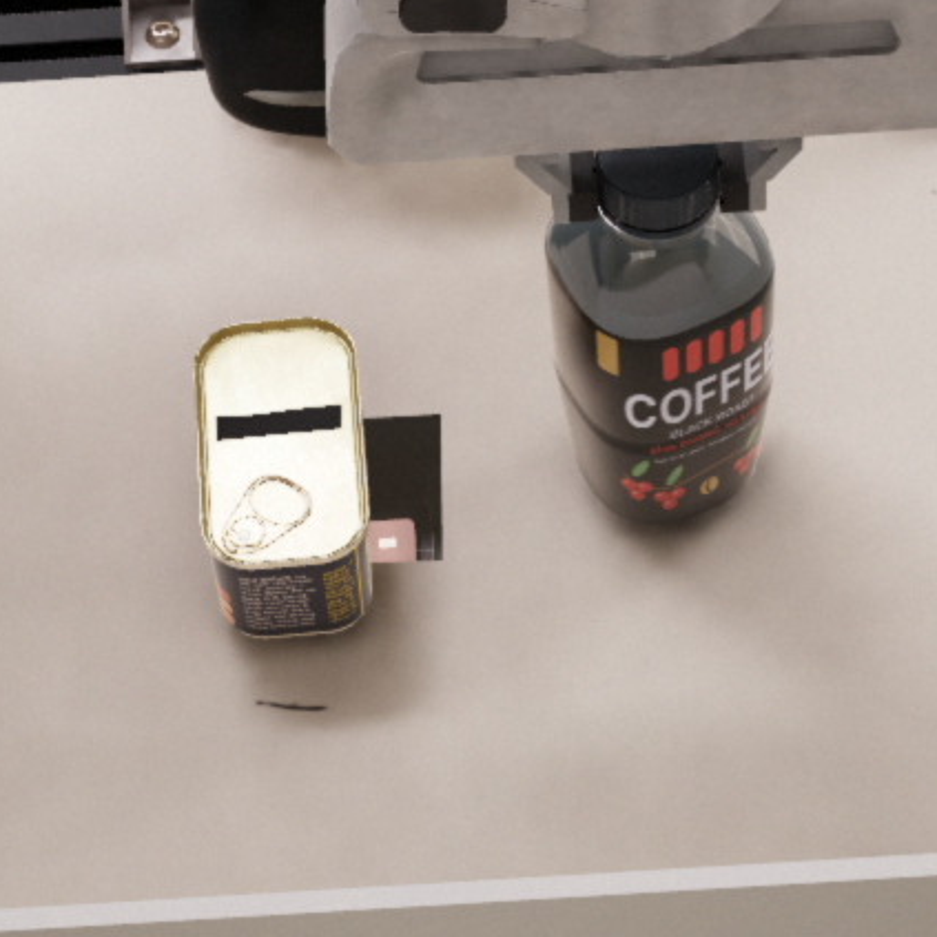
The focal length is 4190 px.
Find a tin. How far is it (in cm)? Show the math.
Position in the image: (258, 419)
Edge pixels: (274, 319), (290, 635)
Span in the image = √((290 − 274)² + (635 − 319)²) = 316 px
Actual span ≈ 10.9 cm
Depth = focal length × actual span ÷ span in the image = 4190 × 10.9 ÷ 316 = 144.5 cm
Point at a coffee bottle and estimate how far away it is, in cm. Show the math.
Position in the image: (659, 393)
Edge pixels: (554, 369), (772, 357)
Span in the image = √((772 − 554)² + (369 − 357)²) = 218 px
Actual span ≈ 7.3 cm
Depth = focal length × actual span ÷ span in the image = 4190 × 7.3 ÷ 218 = 140.3 cm
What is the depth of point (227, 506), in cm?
138.0
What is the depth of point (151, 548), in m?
1.431
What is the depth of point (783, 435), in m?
1.442
